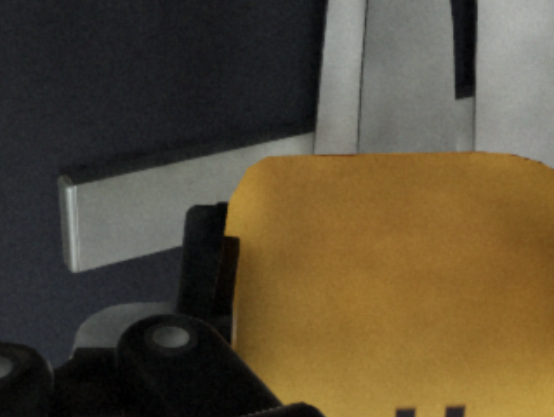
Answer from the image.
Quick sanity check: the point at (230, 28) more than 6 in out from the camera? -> yes
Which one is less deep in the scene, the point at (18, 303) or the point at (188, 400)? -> The closer one is the point at (188, 400).
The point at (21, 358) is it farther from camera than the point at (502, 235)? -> no
